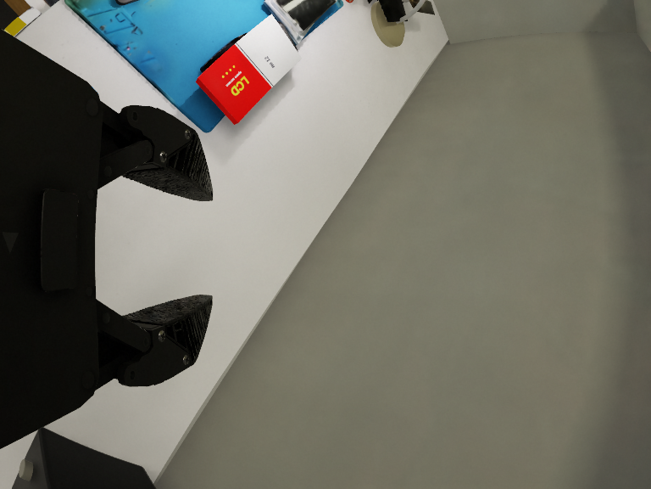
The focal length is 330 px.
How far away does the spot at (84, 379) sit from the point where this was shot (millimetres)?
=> 60
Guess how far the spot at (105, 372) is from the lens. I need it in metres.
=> 0.09
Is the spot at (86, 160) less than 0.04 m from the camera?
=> No
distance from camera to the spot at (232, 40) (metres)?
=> 0.40
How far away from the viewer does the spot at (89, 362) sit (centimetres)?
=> 6
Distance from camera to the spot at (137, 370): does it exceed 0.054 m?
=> Yes
